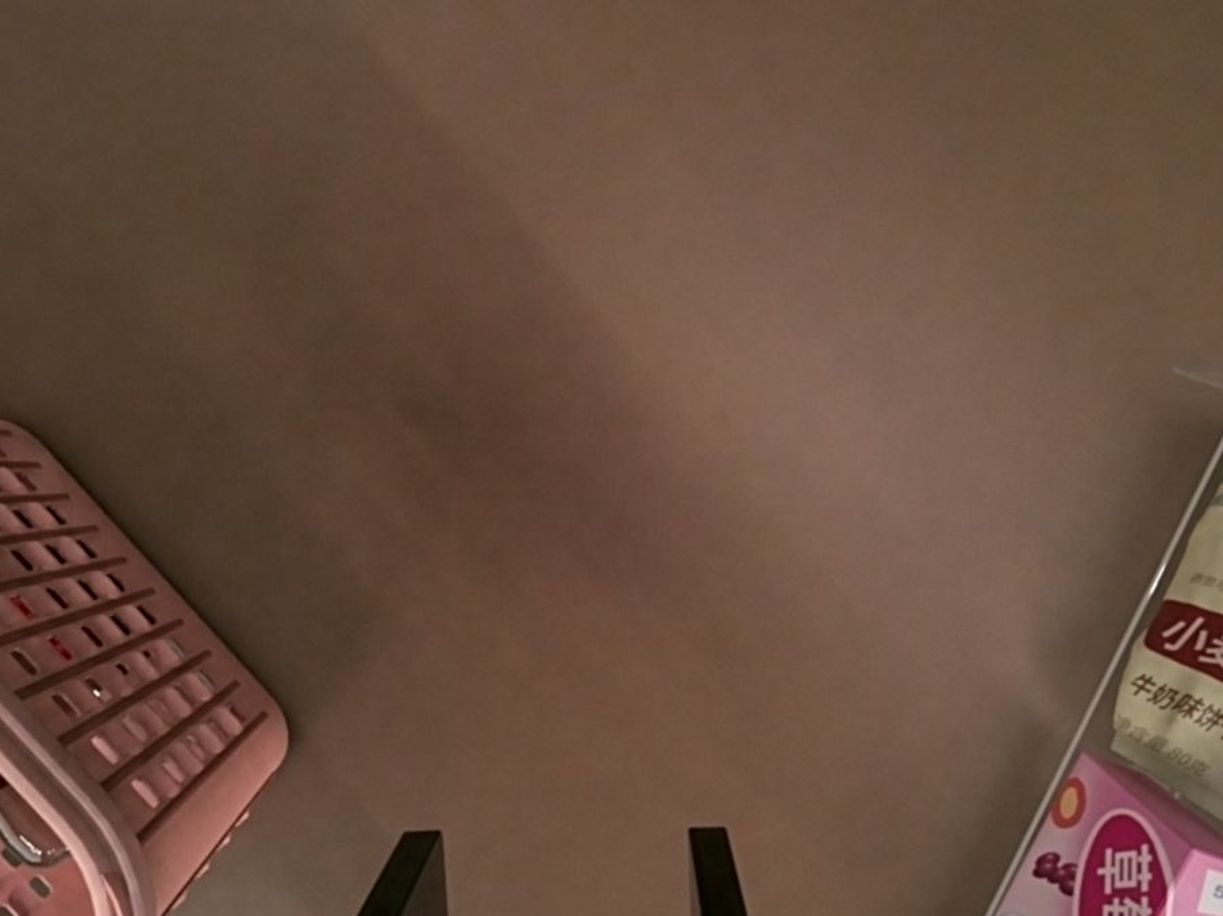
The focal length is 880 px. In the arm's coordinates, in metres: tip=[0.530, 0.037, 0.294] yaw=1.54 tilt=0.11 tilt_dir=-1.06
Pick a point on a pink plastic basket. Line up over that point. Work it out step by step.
Pink plastic basket: pixel (79, 785)
Spot straight below the gripper: (653, 561)
Gap right in the image ≈ -0.186 m
Gap up in the image ≈ -0.039 m
Image right, in the arm's axes = (cos(yaw), sin(yaw)) = (cos(1.54), sin(1.54)) = (0.031, 1.000)
Image up, in the arm's axes = (-sin(yaw), cos(yaw)) = (-1.000, 0.031)
Move = gap right · image right + gap up · image up = -0.186 · (0.031, 1.000) + (-0.039) · (-1.000, 0.031) = (0.033, -0.187) m
New position = tip + move = (0.530, 0.037) + (0.033, -0.187) = (0.563, -0.150) m
Length of the move = √(0.033² + (-0.187)²) = 0.190 m
Lined up before moving (within 0.02 m)? 0.190 ≥ 0.02, so no
